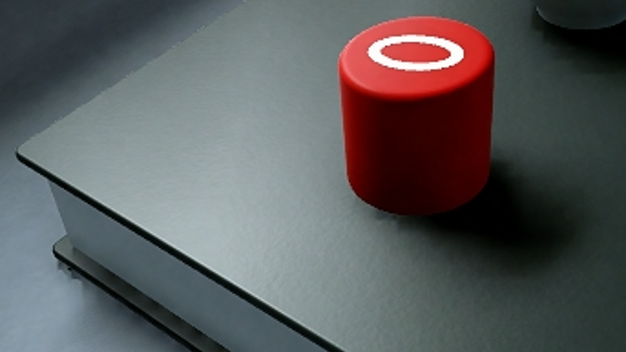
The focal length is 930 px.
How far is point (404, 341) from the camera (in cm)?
15.7
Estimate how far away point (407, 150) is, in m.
0.169
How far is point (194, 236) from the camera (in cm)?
18.5
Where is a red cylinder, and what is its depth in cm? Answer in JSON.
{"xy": [391, 130], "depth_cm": 16.7}
